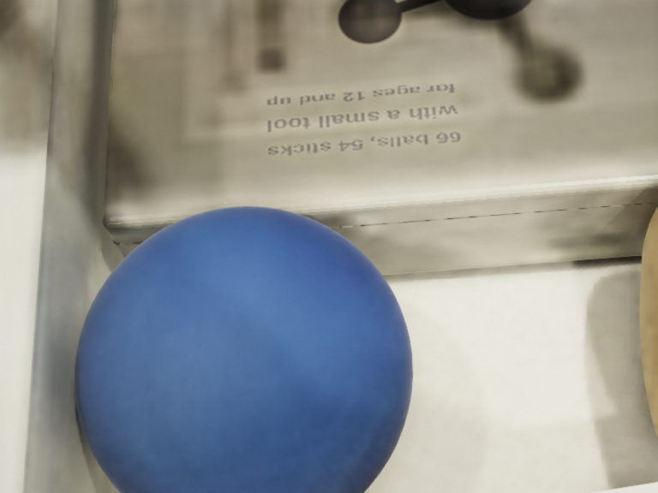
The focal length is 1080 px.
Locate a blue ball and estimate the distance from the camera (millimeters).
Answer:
(242, 359), 177 millimeters

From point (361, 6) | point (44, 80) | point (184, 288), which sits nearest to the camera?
point (184, 288)

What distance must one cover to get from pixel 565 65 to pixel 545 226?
0.034 meters

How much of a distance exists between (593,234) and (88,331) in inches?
4.30

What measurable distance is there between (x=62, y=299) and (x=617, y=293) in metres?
0.122

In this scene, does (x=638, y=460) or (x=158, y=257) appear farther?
(x=638, y=460)

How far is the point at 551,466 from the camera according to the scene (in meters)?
0.229

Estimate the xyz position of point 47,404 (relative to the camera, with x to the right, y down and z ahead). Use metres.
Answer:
(-0.050, 0.028, 0.191)

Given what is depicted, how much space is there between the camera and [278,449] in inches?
7.05

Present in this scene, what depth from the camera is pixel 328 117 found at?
0.226 meters

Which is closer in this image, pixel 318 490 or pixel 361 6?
pixel 318 490

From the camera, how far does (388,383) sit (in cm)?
19.0

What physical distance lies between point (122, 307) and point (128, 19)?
0.083 meters

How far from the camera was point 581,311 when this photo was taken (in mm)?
243

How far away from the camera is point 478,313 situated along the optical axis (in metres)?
0.245

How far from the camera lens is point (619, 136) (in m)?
0.218

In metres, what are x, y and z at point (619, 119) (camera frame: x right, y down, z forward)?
(0.059, -0.026, 0.220)

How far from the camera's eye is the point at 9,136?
8.11 inches
